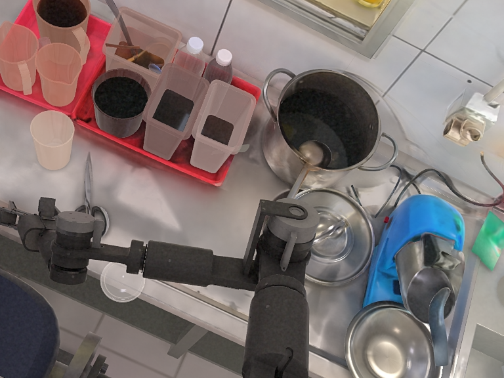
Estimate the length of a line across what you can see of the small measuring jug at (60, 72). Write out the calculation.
Physical size ~ 8.5 cm
Edges: (36, 68), (78, 76)
Size in the image = sqrt((78 - 36)**2 + (76 - 68)**2) = 43 px
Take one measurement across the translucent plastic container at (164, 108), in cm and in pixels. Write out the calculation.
Physical size ~ 10.5 cm
Edges: (147, 101), (194, 122)
Size in the image = sqrt((194 - 147)**2 + (122 - 101)**2) = 51 px
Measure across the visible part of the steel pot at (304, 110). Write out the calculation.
Physical size ~ 26.3 cm
Edges: (264, 129), (381, 129)
Size in the image = 381 - 264 = 117 px
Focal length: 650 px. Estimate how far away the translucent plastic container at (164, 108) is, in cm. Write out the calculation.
Distance = focal length * physical size / size in the image = 650 * 10.5 / 51 = 133.8 cm
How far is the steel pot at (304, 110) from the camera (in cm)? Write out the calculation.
Distance = focal length * physical size / size in the image = 650 * 26.3 / 117 = 146.1 cm
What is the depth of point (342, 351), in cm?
141.2
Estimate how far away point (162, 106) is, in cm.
141.1
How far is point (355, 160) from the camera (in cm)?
147.4
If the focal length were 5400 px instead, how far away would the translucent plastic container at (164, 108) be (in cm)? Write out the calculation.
Distance = focal length * physical size / size in the image = 5400 * 10.5 / 51 = 1111.8 cm
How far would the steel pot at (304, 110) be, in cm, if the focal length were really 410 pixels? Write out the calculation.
Distance = focal length * physical size / size in the image = 410 * 26.3 / 117 = 92.2 cm
